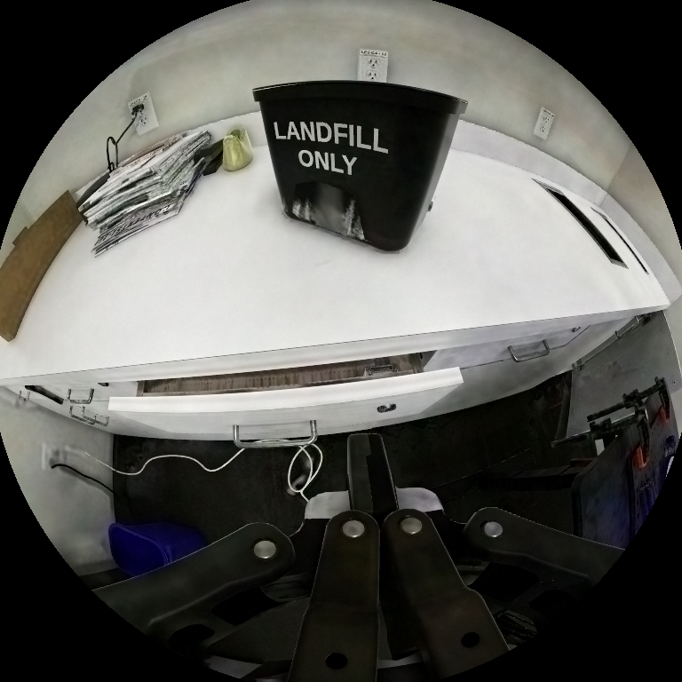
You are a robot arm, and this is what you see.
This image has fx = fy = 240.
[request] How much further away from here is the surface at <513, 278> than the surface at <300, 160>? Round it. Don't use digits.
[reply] five centimetres
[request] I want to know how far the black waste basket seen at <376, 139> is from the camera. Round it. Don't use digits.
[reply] fourteen centimetres
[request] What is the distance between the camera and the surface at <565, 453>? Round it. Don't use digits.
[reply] eighty-three centimetres
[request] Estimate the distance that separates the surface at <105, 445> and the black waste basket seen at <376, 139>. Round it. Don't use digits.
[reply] one hundred forty-four centimetres
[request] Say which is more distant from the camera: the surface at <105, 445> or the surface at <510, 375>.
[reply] the surface at <105, 445>
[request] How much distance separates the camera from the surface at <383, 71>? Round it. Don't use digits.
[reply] thirty-two centimetres
